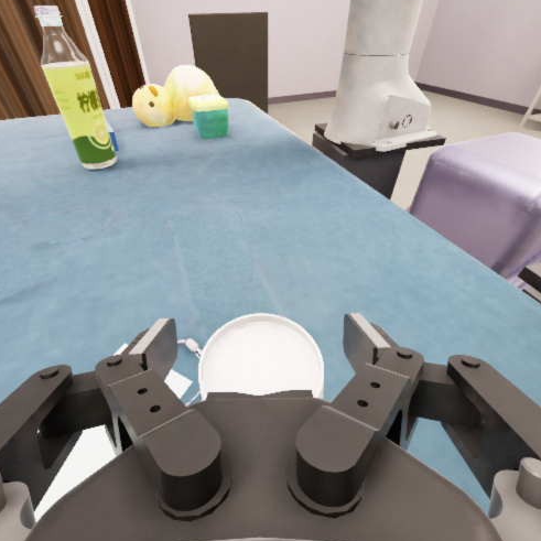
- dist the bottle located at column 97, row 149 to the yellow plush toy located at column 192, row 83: 304 millimeters.
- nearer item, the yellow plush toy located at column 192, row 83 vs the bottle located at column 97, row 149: The bottle.
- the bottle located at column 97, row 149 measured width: 62 millimeters.
